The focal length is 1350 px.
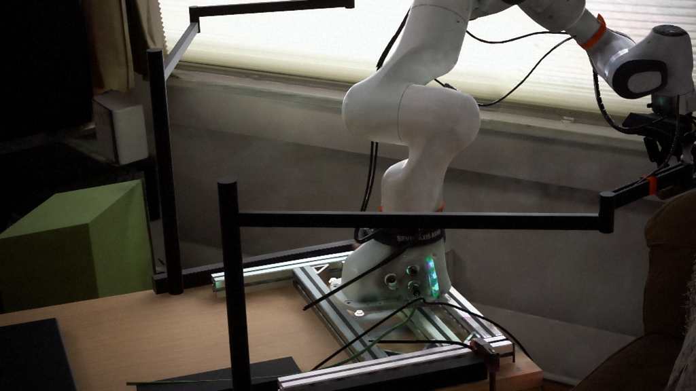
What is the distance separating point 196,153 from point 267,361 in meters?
1.974

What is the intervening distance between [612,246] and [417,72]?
131.1 cm

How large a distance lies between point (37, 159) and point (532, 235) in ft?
4.818

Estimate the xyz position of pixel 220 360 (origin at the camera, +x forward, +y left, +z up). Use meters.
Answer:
(2.379, 0.225, -0.293)

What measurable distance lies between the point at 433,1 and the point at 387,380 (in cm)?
68.7

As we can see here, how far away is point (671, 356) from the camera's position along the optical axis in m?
2.853

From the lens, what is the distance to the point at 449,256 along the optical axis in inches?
149.60

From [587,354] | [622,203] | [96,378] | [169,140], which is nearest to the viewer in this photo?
[622,203]

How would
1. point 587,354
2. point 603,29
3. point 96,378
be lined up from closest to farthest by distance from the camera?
point 96,378 → point 603,29 → point 587,354

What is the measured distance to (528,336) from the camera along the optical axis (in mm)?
3751

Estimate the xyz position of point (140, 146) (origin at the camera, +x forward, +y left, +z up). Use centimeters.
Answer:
(386.2, 59.6, 14.1)

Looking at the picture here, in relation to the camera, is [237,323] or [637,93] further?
[637,93]

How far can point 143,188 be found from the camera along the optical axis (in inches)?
124.20

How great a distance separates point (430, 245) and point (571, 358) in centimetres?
139.9

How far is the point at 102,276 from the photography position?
297.1 cm

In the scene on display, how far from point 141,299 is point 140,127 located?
4.200ft

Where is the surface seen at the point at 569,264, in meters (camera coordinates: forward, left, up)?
(3.623, -0.596, -0.186)

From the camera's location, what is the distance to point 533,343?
12.301 feet

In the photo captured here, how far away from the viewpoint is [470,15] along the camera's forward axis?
2.452m

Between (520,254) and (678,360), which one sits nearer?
(678,360)

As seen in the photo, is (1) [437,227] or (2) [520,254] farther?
(2) [520,254]

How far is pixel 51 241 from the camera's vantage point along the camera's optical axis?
9.429ft

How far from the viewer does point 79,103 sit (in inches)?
154.04
